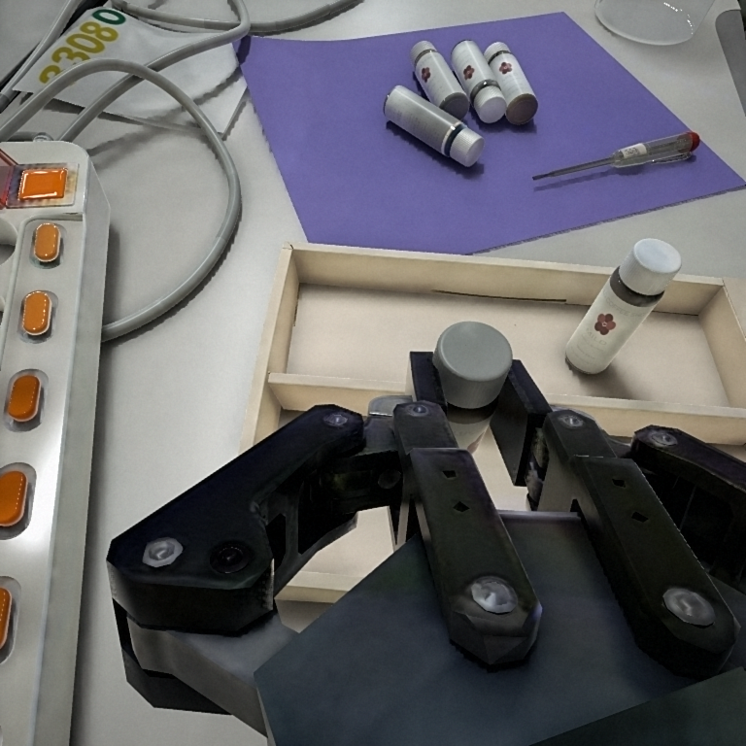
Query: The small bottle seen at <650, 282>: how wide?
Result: Width-wise, the small bottle seen at <650, 282> comes in at 23 millimetres.
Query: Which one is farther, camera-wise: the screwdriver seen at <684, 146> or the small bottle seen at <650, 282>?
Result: Of the two, the screwdriver seen at <684, 146> and the small bottle seen at <650, 282>, the farther is the screwdriver.
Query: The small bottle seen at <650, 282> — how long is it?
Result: The length of the small bottle seen at <650, 282> is about 78 millimetres.
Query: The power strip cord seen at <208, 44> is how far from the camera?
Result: From where the picture was taken, the power strip cord seen at <208, 44> is about 381 millimetres away.
